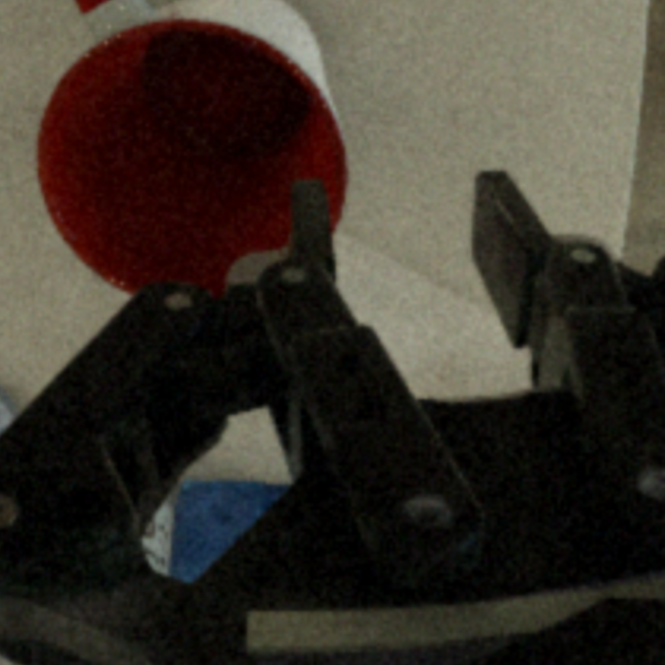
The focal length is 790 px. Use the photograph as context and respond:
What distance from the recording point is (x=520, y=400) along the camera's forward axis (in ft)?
0.344

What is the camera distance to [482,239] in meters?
0.165

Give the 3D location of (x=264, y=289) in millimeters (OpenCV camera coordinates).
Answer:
(-11, -7, 123)

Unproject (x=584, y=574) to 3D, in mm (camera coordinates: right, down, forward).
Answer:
(27, 26, 79)

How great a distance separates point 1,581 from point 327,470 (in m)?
0.040

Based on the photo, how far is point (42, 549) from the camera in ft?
0.262

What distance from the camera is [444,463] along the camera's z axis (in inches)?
3.34

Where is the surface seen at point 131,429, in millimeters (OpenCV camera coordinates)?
(-27, 14, 105)

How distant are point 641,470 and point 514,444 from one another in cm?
1.9

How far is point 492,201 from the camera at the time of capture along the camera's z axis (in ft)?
0.504

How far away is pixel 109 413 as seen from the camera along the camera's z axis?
0.325 ft

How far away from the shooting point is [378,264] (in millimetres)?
348

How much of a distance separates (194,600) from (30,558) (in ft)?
0.061

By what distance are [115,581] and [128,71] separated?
0.727 feet

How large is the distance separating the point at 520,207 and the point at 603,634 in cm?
11.5

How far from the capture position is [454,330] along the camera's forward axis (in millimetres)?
368

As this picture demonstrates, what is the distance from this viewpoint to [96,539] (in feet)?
0.266
